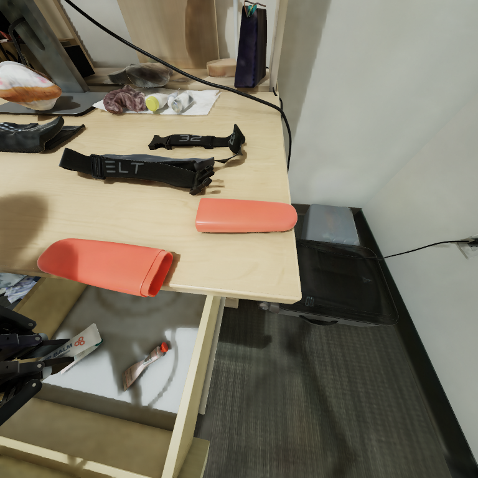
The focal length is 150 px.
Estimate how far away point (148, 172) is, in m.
0.19
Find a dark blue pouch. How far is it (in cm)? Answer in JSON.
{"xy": [250, 78], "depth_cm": 38.6}
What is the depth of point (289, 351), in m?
0.71
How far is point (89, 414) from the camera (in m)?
0.23
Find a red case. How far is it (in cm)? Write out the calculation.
Position in the image: (94, 258)
Edge pixels: (40, 255), (166, 275)
Span in the image = sqrt((166 - 40)^2 + (275 - 255)^2) = 128 px
Physical span: about 11.7 cm
Distance = focal length * physical span / span in the image = 150 * 11.7 / 128 = 13.7 cm
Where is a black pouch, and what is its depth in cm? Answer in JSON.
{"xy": [42, 134], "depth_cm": 24.7}
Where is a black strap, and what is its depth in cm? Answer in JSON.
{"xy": [115, 165], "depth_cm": 19.6}
